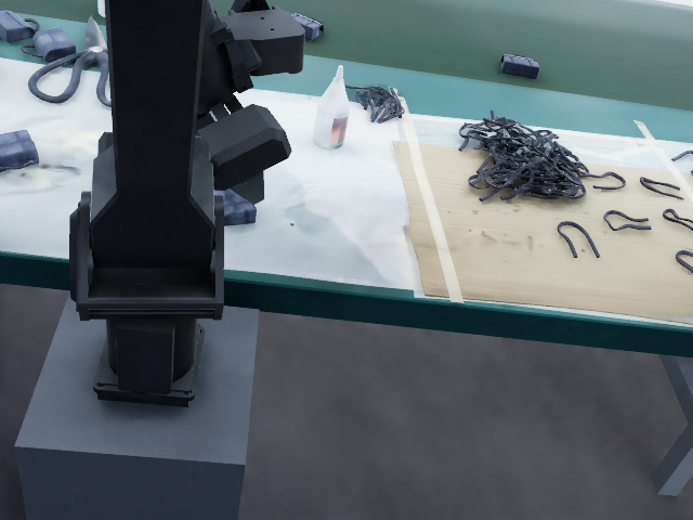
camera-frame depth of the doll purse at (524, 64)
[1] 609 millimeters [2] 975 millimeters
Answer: [2]
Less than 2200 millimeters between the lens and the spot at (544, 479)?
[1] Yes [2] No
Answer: [1]
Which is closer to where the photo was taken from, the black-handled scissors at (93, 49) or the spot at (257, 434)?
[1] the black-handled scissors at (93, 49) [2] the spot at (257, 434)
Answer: [1]
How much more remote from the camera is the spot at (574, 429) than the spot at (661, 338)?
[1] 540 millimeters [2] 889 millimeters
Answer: [2]
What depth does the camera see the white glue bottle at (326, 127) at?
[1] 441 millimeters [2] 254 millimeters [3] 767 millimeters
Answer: [3]
